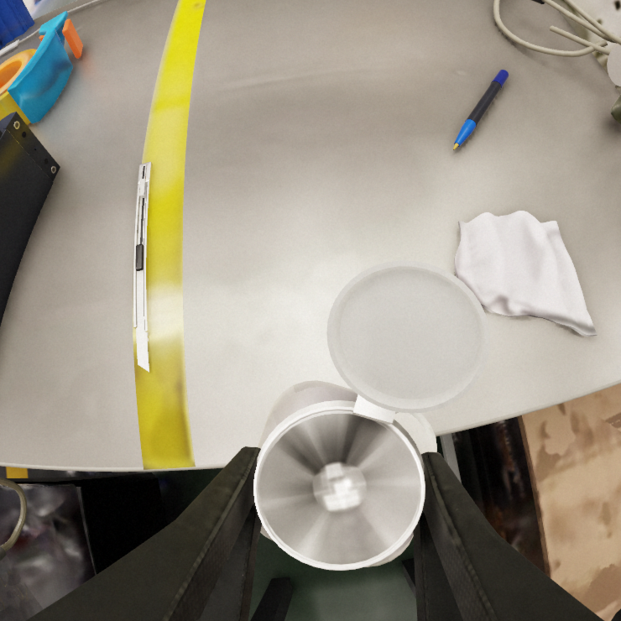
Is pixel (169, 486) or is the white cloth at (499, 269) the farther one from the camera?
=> The more distant is pixel (169, 486).
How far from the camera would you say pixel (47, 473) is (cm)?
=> 89.4 centimetres.
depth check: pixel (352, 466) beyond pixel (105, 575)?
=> yes
